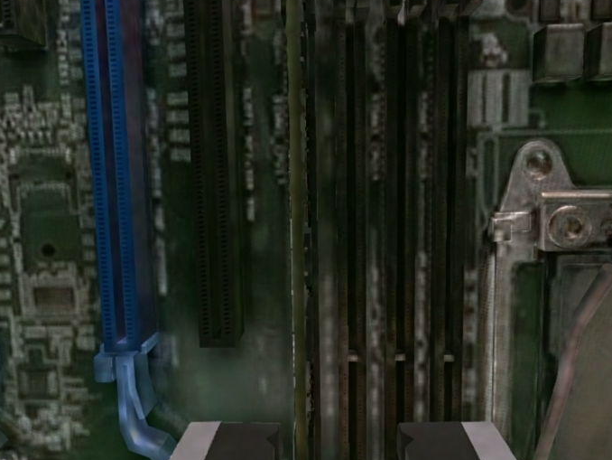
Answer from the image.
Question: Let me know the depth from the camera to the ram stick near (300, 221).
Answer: 8.3 centimeters.

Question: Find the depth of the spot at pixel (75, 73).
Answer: 11.5 centimeters.

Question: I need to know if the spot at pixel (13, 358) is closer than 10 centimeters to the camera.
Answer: Nope.

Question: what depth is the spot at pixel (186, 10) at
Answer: 10.2 centimeters.

